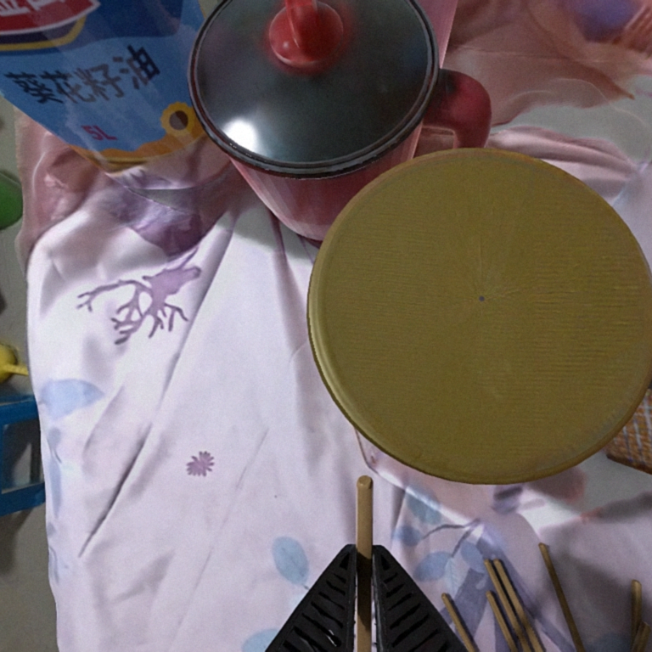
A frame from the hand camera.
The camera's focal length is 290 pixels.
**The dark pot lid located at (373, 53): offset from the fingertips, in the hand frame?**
right: 7 mm / up: 193 mm / forward: 158 mm

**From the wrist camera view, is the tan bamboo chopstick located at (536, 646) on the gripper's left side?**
no

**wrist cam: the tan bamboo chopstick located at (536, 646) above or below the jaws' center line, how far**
down: 213 mm

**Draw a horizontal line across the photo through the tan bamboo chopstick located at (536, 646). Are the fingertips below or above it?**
above

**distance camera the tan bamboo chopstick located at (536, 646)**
roughly 225 mm

